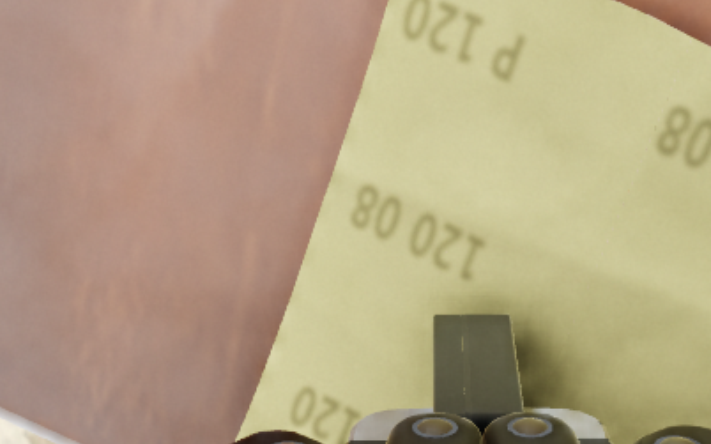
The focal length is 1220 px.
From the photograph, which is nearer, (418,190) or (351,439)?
(351,439)

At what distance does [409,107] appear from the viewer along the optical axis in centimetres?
19.8

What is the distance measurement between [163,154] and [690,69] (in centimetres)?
9.7

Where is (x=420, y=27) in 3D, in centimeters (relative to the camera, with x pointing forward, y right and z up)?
(19.2, 1.0, 3.1)

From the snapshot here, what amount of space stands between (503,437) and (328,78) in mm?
78

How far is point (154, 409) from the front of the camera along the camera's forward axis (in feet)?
0.787

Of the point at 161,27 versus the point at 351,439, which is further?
the point at 161,27

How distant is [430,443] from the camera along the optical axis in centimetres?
15.0

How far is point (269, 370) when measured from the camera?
0.221 meters

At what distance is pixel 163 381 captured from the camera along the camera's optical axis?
237 mm

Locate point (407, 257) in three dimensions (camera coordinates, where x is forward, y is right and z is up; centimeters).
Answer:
(20.5, 0.9, -0.6)

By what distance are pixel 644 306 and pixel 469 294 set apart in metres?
0.029

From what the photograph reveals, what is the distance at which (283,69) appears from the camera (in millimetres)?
208

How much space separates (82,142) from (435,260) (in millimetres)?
73

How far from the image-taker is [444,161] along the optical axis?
0.198 m

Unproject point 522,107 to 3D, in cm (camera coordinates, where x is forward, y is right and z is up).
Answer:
(18.9, 2.6, 1.8)

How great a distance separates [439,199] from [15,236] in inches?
3.59

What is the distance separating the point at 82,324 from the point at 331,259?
0.195 ft

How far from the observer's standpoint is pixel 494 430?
153 millimetres

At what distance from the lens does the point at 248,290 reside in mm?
223
